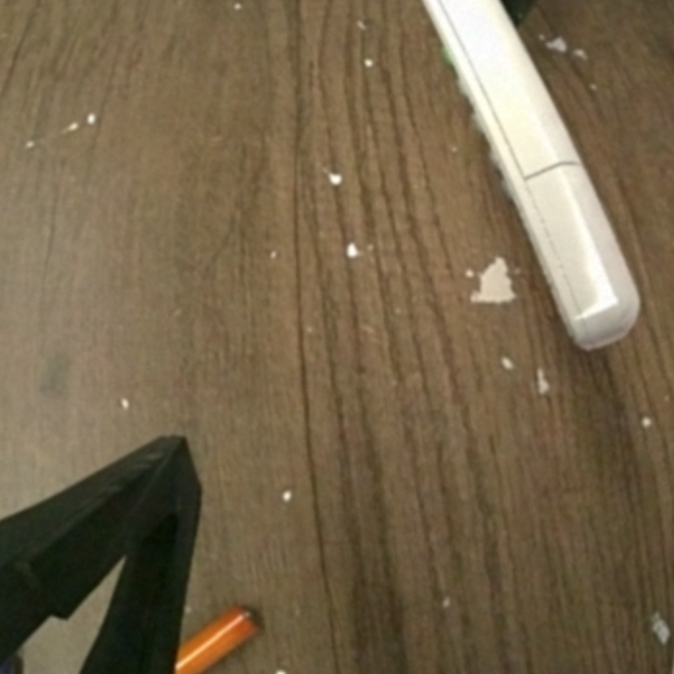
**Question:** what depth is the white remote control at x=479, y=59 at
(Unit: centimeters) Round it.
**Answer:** 12 cm

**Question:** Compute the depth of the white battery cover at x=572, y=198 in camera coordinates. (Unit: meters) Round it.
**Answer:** 0.11 m

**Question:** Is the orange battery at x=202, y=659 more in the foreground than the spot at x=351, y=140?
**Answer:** yes

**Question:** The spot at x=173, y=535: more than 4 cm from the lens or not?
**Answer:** yes

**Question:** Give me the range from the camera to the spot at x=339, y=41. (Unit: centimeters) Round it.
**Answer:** 26 cm

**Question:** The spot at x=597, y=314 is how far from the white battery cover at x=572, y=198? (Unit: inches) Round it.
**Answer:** 1 in

